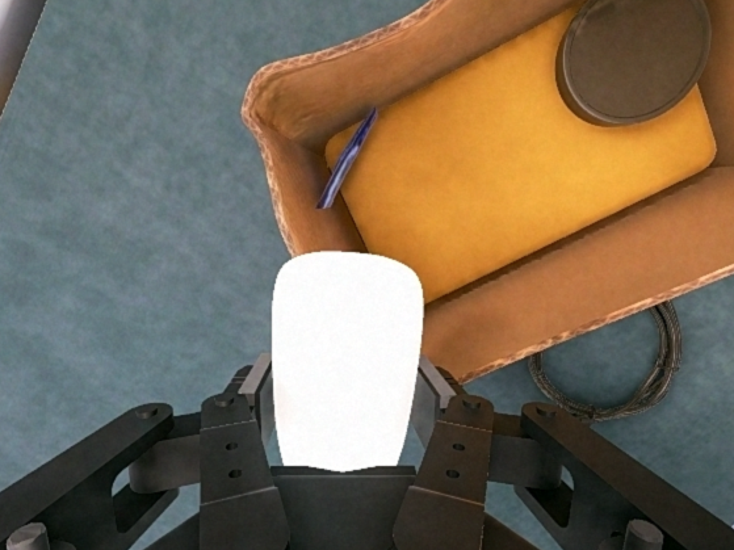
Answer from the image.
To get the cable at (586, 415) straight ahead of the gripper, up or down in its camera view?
Down.
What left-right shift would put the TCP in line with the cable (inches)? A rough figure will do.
8 inches right.
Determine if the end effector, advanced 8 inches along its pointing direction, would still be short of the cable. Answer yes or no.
No.
